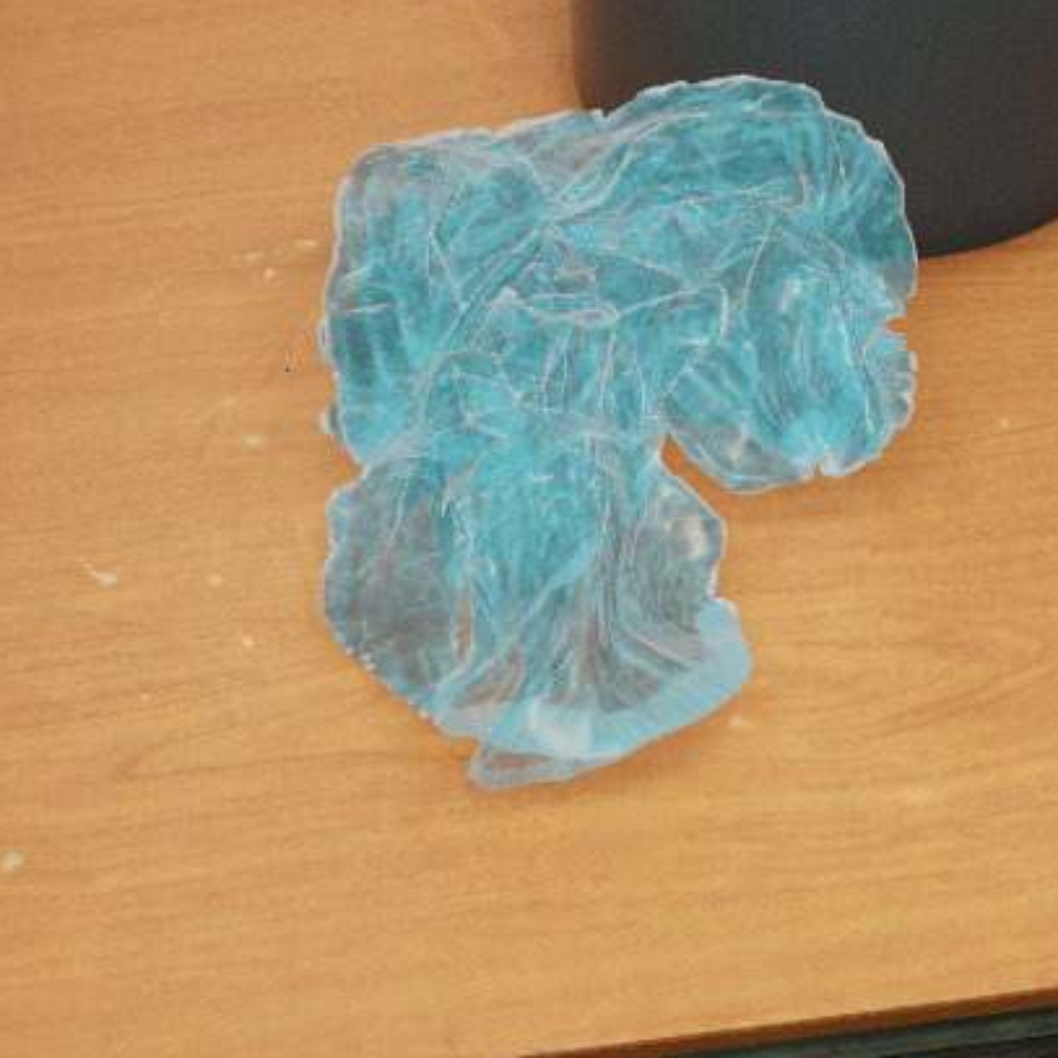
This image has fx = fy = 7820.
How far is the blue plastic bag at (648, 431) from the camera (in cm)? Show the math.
Real size: about 17.0 cm
Opposite edges: (331, 436), (904, 428)
Size in the image = sqrt((904 - 331)^2 + (436 - 428)^2) = 573 px
Depth = focal length * real size / size in the image = 7820 * 17.0 / 573 = 232.0 cm
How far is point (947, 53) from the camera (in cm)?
238.9
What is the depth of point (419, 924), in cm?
224.9
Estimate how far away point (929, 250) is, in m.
2.454
